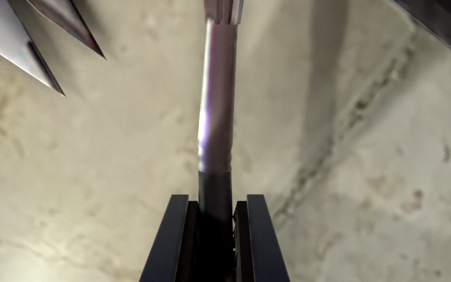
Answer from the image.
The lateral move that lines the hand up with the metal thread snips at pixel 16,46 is 0.046 m left.
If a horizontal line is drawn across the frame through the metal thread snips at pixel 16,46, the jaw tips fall below it.
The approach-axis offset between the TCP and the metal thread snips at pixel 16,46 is 0.019 m.
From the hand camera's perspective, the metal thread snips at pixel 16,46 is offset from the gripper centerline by 0.042 m up.
